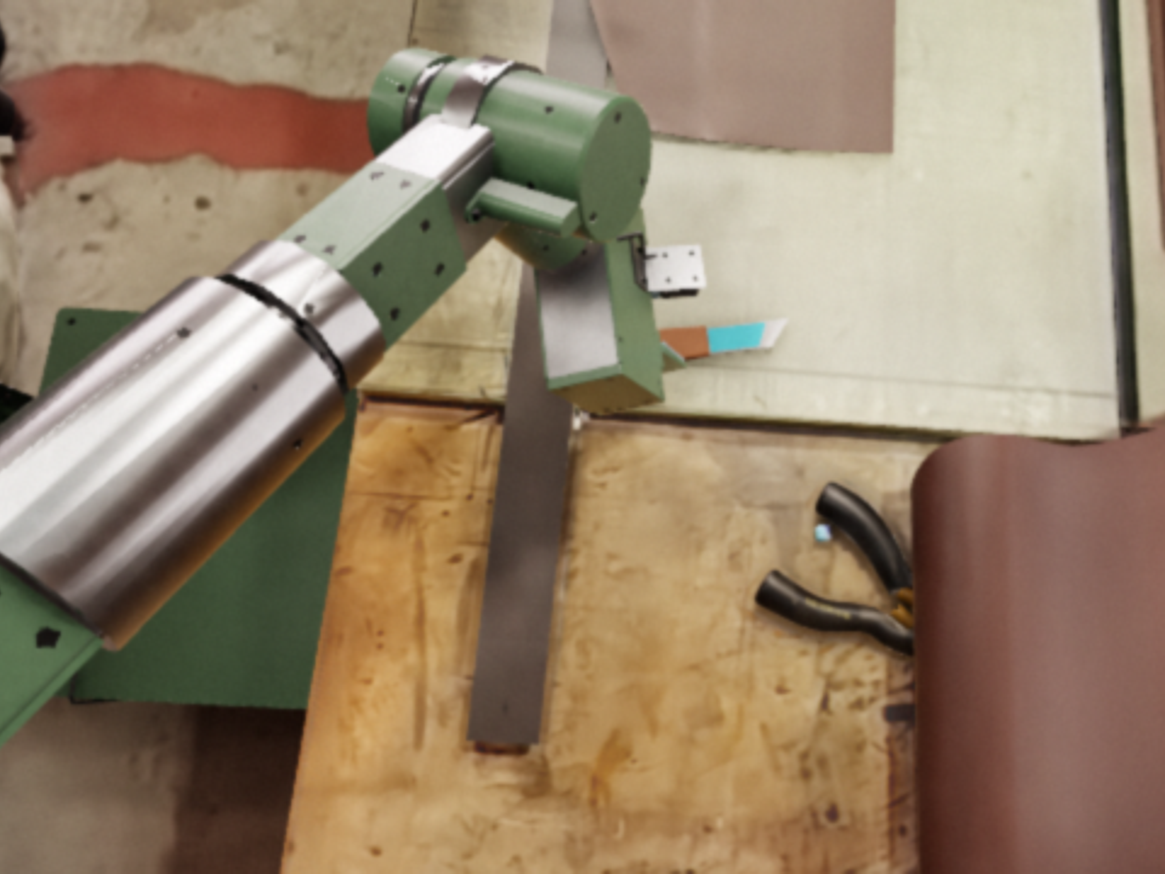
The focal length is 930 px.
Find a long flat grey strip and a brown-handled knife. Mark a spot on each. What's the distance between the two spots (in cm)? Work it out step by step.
Long flat grey strip: pixel (530, 545), depth ≈ 64.9 cm
Brown-handled knife: pixel (724, 338), depth ≈ 68.6 cm
Offset in the image plane ≈ 20.1 cm
Depth offset = 68.6 - 64.9 = 3.7 cm
Distance = sqrt(offset in the image plane^2 + depth offset^2) = sqrt(20.1^2 + 3.7^2) = 20.4 cm
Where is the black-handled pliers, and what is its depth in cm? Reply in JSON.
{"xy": [848, 511], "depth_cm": 66.7}
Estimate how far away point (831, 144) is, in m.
0.730
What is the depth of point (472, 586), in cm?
66.6
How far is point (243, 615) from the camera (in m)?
1.192
